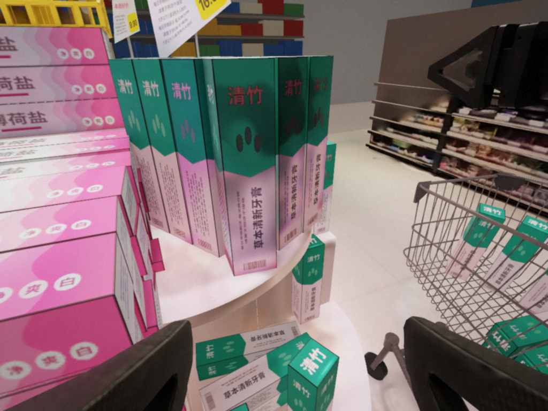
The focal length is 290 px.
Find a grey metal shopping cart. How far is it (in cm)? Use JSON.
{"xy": [502, 181], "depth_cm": 78.1}
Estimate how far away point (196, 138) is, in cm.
29.0
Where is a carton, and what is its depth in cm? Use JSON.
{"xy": [250, 160], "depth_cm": 26.7}
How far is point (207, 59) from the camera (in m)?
0.236
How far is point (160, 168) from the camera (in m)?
0.350
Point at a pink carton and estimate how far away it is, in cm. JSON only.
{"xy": [58, 42], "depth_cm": 33.8}
